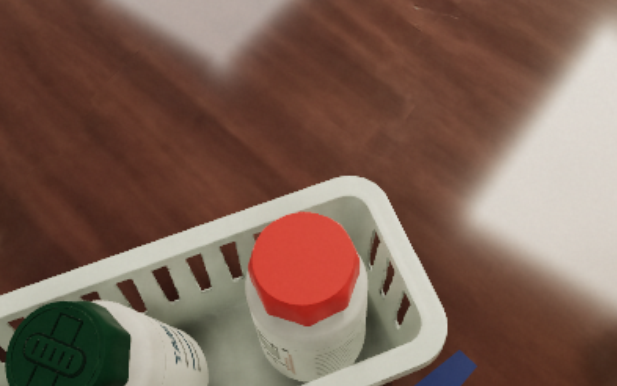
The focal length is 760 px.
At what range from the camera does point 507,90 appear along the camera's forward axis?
0.39 metres

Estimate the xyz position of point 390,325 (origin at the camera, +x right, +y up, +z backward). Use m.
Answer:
(0.034, -0.055, -0.311)

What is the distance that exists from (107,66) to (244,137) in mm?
88

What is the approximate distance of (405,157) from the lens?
370 mm

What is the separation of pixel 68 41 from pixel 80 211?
10.8cm

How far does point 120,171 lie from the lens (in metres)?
0.37

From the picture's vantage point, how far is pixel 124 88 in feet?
1.31

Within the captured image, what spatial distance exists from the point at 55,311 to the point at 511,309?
0.19 m

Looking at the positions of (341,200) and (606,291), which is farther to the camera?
(606,291)

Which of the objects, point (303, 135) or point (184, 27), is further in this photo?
point (184, 27)

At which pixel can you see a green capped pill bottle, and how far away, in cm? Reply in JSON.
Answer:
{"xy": [129, 358], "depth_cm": 25.1}

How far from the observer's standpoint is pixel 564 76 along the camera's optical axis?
0.39m

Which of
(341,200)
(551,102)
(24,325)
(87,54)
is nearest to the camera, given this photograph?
(24,325)

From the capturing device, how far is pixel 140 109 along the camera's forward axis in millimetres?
392

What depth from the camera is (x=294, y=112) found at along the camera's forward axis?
387 mm

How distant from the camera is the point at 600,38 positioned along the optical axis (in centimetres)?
40.2

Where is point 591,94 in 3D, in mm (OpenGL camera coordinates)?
(145, 50, -384)

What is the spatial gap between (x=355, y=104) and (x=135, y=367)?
0.620 ft
